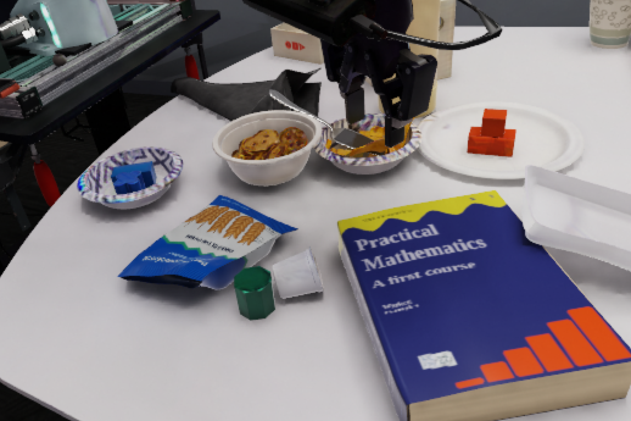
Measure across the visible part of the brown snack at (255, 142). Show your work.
Real span ≈ 5.8 cm
Edges: (243, 148), (278, 134)
Span in the image = √((278 - 243)² + (148 - 134)²) = 38 px
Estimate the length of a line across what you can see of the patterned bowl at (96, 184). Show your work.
Real span ≈ 14.9 cm
Edges: (77, 192), (182, 166)
Span in the image = √((182 - 77)² + (192 - 166)²) = 108 px
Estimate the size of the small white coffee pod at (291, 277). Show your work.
Real span ≈ 4.7 cm
Edges: (275, 283), (319, 268)
Span in the image = √((319 - 275)² + (283 - 268)²) = 46 px
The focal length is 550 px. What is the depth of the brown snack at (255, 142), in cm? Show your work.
Depth = focal length × real span / span in the image = 550 × 5.8 / 38 = 83.9 cm
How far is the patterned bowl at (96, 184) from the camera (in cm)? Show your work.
Depth = focal length × real span / span in the image = 550 × 14.9 / 108 = 75.9 cm
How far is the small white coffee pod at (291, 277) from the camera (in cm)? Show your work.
Depth = focal length × real span / span in the image = 550 × 4.7 / 46 = 56.2 cm
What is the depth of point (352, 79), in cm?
57.5
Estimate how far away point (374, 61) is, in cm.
50.4
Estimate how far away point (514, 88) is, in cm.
91.4
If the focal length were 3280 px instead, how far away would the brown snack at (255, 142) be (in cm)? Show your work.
Depth = focal length × real span / span in the image = 3280 × 5.8 / 38 = 500.6 cm
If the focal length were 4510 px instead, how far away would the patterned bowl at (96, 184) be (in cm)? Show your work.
Depth = focal length × real span / span in the image = 4510 × 14.9 / 108 = 622.2 cm
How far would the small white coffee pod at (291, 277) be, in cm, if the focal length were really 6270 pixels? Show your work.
Depth = focal length × real span / span in the image = 6270 × 4.7 / 46 = 640.6 cm
